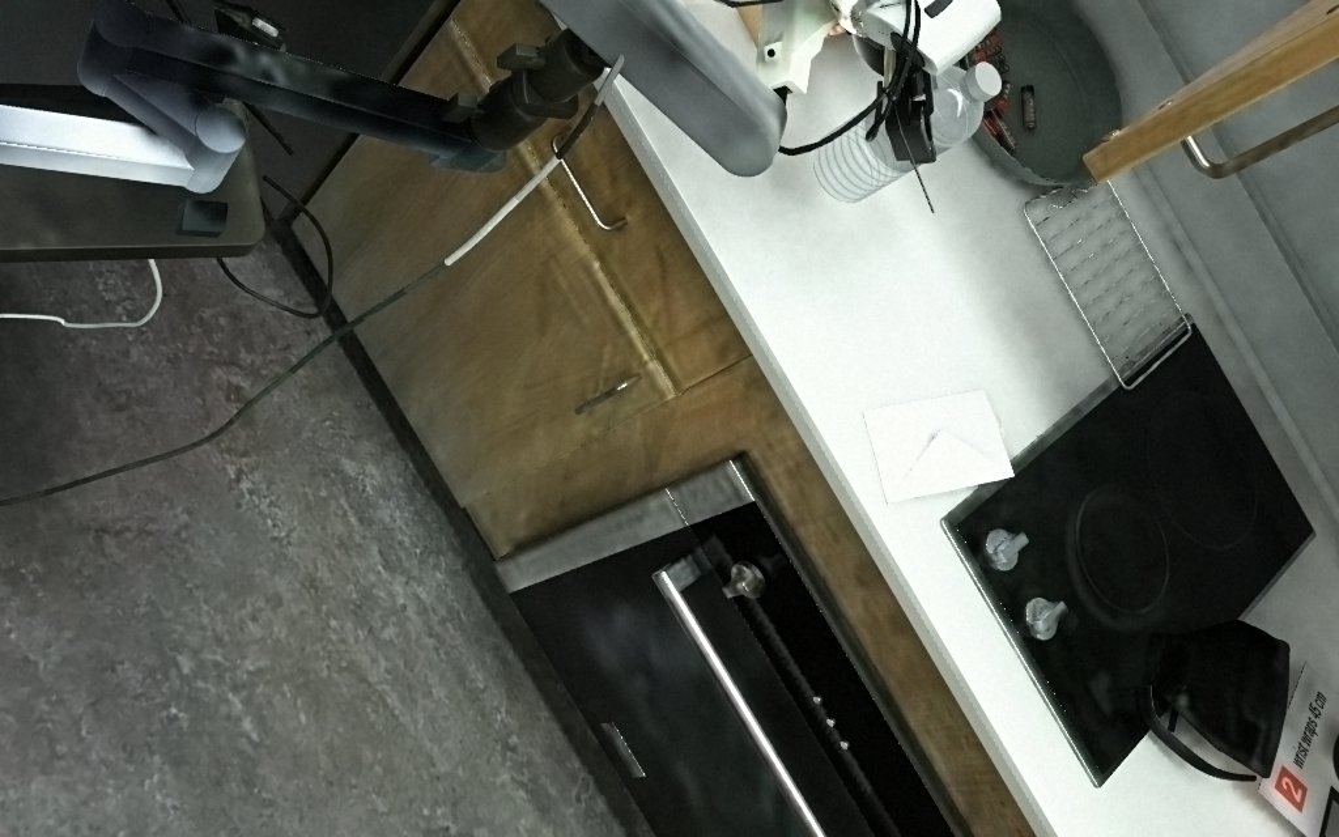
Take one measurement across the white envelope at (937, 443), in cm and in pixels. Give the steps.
Real size ≈ 9.2 cm
Endpoints: (928, 399), (948, 491)
Size in pixels = √((948 - 928)² + (491 - 399)²) = 94 px
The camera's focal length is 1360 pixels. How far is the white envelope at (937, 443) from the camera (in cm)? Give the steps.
Depth = focal length · real size / size in pixels = 1360 · 9.2 / 94 = 133.1 cm
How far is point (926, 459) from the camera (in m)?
1.295
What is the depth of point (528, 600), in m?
1.815
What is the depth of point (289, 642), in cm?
181.6
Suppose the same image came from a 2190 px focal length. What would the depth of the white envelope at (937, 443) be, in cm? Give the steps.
Depth = focal length · real size / size in pixels = 2190 · 9.2 / 94 = 214.3 cm
